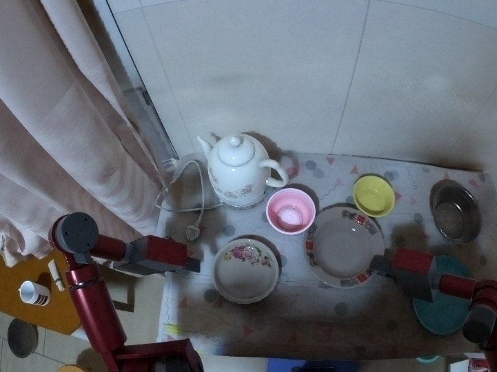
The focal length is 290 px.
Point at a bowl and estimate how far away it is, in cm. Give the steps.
Position in the image: (293, 207)
Endpoints: (266, 211), (315, 211)
Apparent size = 315 - 266 = 49 px
Real size: about 11.8 cm
Depth = focal length * real size / apparent size = 290 * 11.8 / 49 = 69.8 cm
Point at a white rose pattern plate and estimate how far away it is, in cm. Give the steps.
Position in the image: (240, 259)
Endpoints: (210, 271), (278, 271)
Apparent size = 278 - 210 = 68 px
Real size: about 15.5 cm
Depth = focal length * real size / apparent size = 290 * 15.5 / 68 = 66.1 cm
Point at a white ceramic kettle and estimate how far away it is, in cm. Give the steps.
Position in the image: (249, 178)
Endpoints: (209, 174), (268, 154)
Apparent size = sqrt((268 - 209)^2 + (174 - 154)^2) = 62 px
Real size: about 14.6 cm
Depth = focal length * real size / apparent size = 290 * 14.6 / 62 = 68.3 cm
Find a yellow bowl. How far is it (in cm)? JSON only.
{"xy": [376, 191], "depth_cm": 71.6}
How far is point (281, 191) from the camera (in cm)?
69.5
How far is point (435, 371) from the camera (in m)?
1.005
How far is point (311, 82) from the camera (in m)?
0.573
